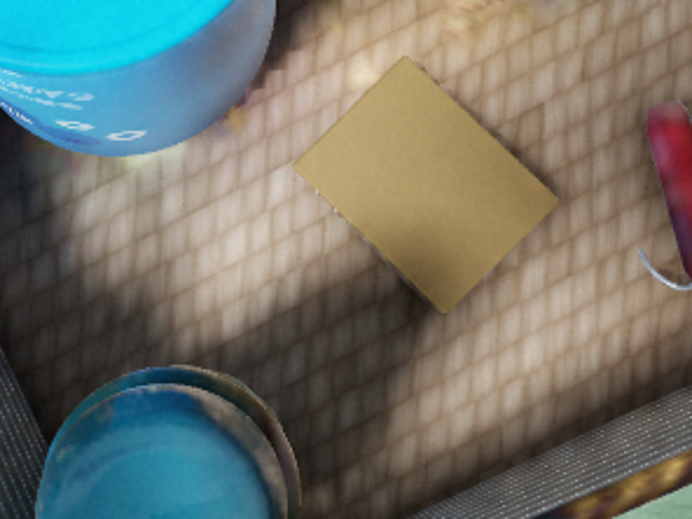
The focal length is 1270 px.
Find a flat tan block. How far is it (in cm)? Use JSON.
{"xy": [459, 174], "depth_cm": 37.8}
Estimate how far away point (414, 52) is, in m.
0.385
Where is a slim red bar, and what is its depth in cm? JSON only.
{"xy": [674, 134], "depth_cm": 37.6}
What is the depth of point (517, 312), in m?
0.384
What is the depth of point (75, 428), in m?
0.253
